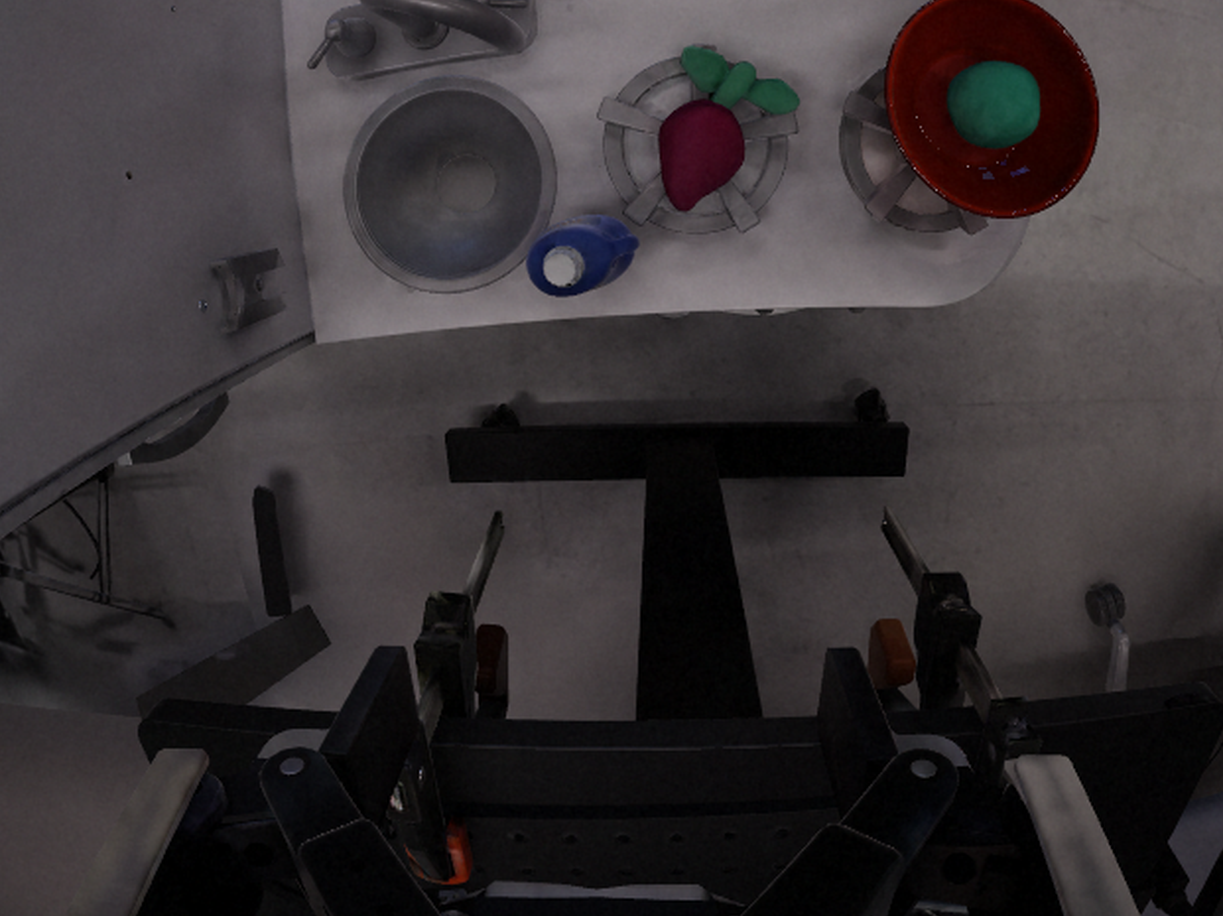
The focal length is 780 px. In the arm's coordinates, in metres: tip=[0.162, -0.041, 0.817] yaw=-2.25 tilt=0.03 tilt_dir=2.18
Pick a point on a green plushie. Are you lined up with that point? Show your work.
Green plushie: at (973, 103)
Where the gripper would land: (654, 264)
Gap right in the picture ≈ 0.212 m
Gap up in the picture ≈ 0.167 m
Picture right, in the arm's axes = (cos(yaw), sin(yaw)) = (cos(-2.25), sin(-2.25)) = (-0.628, -0.778)
Picture up, in the arm's axes = (-sin(yaw), cos(yaw)) = (0.778, -0.628)
Move = gap right × picture right + gap up × picture up = 0.212 × (-0.628, -0.778) + 0.167 × (0.778, -0.628) = (-0.003, -0.270) m
New position = tip + move = (0.162, -0.041) + (-0.003, -0.270) = (0.159, -0.311) m
Length of the move = √((-0.003)² + (-0.270)²) = 0.270 m
Lined up (within 0.02 m)? 0.270 ≥ 0.02, so no
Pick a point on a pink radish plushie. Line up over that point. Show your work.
Pink radish plushie: at (690, 158)
Where the gripper would land: (654, 264)
Gap right in the picture ≈ 0.027 m
Gap up in the picture ≈ 0.117 m
Picture right, in the arm's axes = (cos(yaw), sin(yaw)) = (cos(-2.25), sin(-2.25)) = (-0.628, -0.778)
Picture up, in the arm's axes = (-sin(yaw), cos(yaw)) = (0.778, -0.628)
Move = gap right × picture right + gap up × picture up = 0.027 × (-0.628, -0.778) + 0.117 × (0.778, -0.628) = (0.074, -0.094) m
New position = tip + move = (0.162, -0.041) + (0.074, -0.094) = (0.236, -0.135) m
Length of the move = √(0.074² + (-0.094)²) = 0.120 m
Lined up before the move (within 0.02 m)? 0.120 ≥ 0.02, so no
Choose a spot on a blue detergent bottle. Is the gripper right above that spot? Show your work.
Blue detergent bottle: at (605, 235)
Where the gripper would land: (654, 264)
Gap right in the picture ≈ -0.025 m
Gap up in the picture ≈ 0.068 m
Picture right, in the arm's axes = (cos(yaw), sin(yaw)) = (cos(-2.25), sin(-2.25)) = (-0.628, -0.778)
Picture up, in the arm's axes = (-sin(yaw), cos(yaw)) = (0.778, -0.628)
Move = gap right × picture right + gap up × picture up = -0.025 × (-0.628, -0.778) + 0.068 × (0.778, -0.628) = (0.069, -0.023) m
New position = tip + move = (0.162, -0.041) + (0.069, -0.023) = (0.231, -0.064) m
Length of the move = √(0.069² + (-0.023)²) = 0.073 m
Lined up (within 0.02 m)? 0.073 ≥ 0.02, so no
